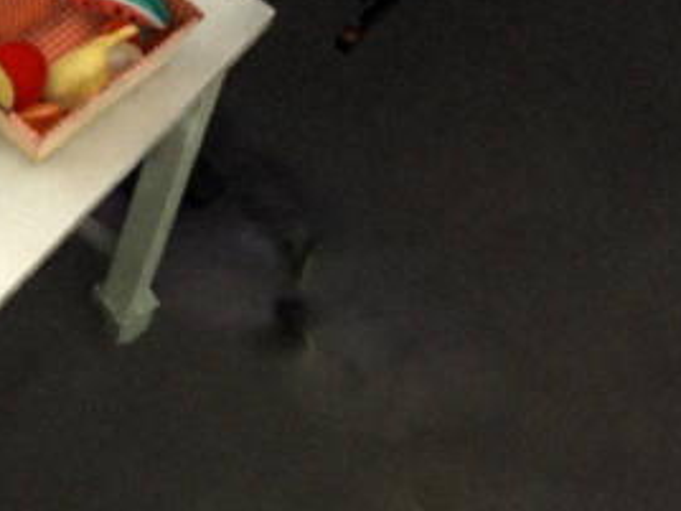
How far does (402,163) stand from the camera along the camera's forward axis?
3198 millimetres

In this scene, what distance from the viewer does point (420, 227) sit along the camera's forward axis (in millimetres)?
3144

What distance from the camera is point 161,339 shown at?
9.590ft

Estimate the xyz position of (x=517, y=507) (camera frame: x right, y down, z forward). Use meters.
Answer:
(0.263, 0.376, 2.936)

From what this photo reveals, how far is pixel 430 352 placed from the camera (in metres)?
3.032

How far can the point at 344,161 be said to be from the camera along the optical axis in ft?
10.406

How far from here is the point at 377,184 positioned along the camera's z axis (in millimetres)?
3165

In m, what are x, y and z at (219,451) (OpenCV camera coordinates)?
(-0.178, 0.289, 2.856)

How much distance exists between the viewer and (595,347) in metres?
3.114

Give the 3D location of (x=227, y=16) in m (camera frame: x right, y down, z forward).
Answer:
(-0.134, -0.285, 2.294)

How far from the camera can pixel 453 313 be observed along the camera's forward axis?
3.078 m

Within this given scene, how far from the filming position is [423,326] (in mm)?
3052
